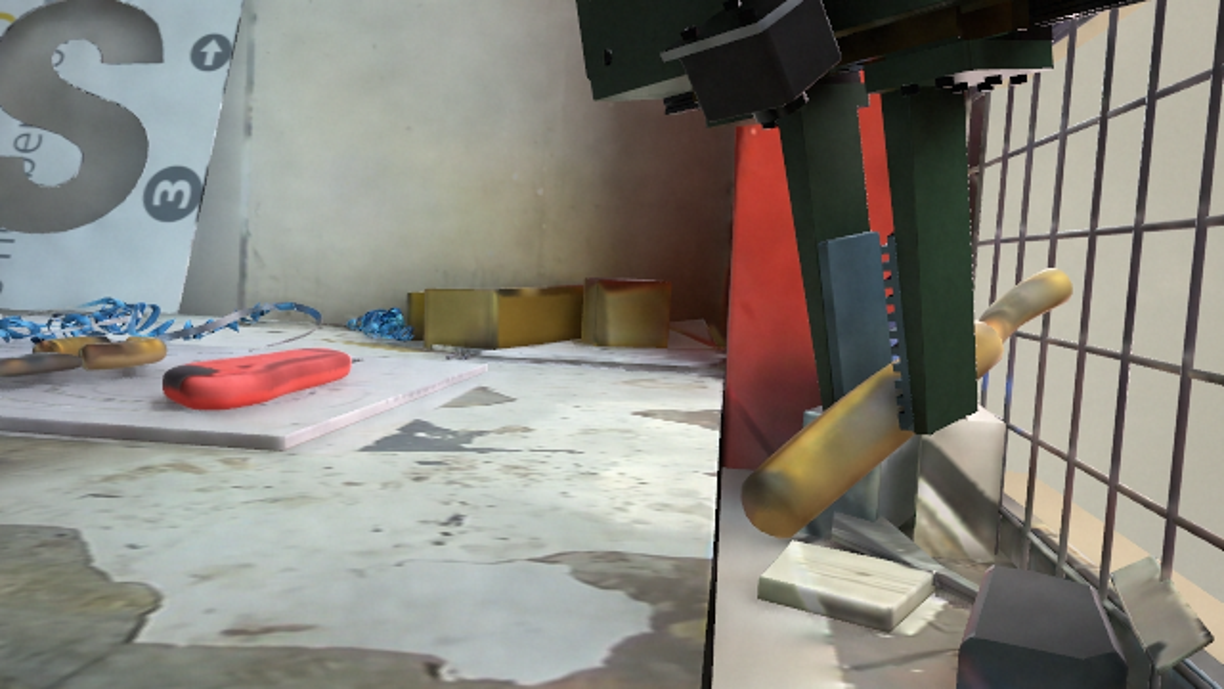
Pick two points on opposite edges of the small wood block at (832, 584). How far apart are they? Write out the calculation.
True span ≈ 7.2 cm
Endpoints: (765, 570), (921, 603)
Apparent span = √((921 − 765)² + (603 − 570)²) = 159 px
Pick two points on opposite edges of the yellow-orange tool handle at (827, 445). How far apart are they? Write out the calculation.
True span ≈ 1.7 cm
Endpoints: (809, 423), (858, 481)
Apparent span = √((858 − 809)² + (481 − 423)²) = 76 px
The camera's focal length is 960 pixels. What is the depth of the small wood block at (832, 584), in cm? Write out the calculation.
Depth = focal length × true span / apparent span = 960 × 7.2 / 159 = 43.5 cm
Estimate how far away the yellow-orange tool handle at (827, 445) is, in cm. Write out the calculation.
Depth = focal length × true span / apparent span = 960 × 1.7 / 76 = 21.5 cm
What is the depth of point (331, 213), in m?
1.113
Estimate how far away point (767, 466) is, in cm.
21.0
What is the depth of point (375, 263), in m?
1.111
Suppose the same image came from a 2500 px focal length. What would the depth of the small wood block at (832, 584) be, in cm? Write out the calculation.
Depth = focal length × true span / apparent span = 2500 × 7.2 / 159 = 113.2 cm
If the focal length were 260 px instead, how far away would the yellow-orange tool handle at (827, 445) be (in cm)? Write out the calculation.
Depth = focal length × true span / apparent span = 260 × 1.7 / 76 = 5.8 cm
